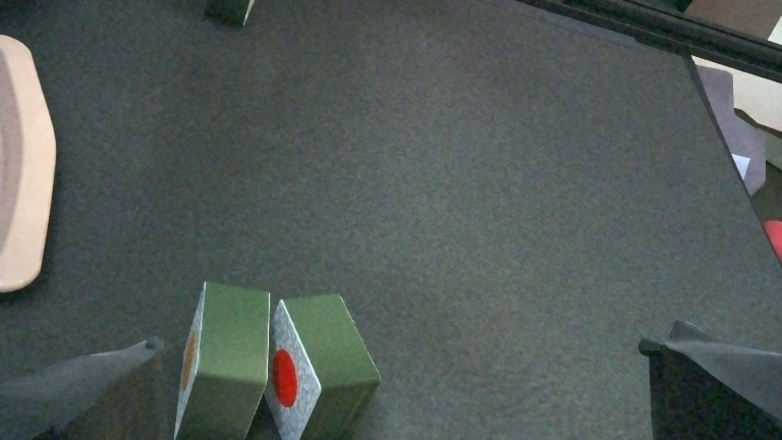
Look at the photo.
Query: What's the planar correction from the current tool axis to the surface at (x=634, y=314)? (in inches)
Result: 4.2 to the right, 6.1 down
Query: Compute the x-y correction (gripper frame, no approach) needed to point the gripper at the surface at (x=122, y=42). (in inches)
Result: 5.0 to the left, 2.0 down
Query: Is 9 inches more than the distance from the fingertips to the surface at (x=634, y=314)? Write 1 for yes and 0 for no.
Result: 0
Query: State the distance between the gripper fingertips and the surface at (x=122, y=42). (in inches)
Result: 14.7
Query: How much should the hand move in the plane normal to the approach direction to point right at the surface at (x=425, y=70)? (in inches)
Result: 0.7 to the right, 3.3 down
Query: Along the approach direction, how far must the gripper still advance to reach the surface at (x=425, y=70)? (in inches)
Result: 16.3
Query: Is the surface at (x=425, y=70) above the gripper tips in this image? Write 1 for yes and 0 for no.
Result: 1
